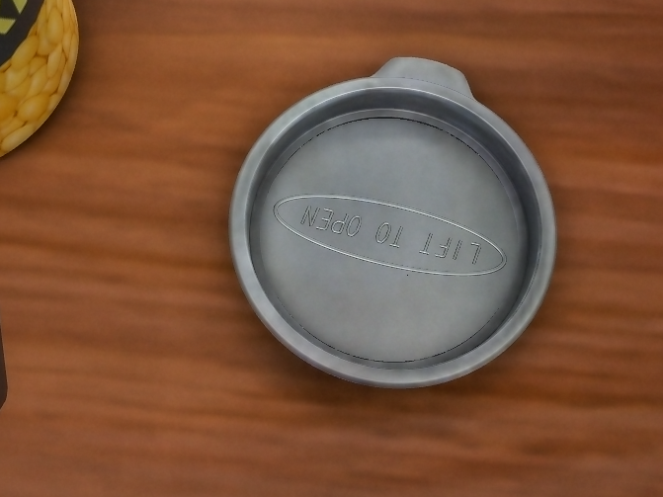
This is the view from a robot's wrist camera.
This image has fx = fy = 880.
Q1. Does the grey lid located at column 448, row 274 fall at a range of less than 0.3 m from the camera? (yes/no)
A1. yes

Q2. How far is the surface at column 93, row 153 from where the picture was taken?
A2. about 0.190 m

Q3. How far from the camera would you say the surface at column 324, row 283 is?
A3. about 0.181 m

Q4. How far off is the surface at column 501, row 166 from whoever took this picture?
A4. about 0.191 m

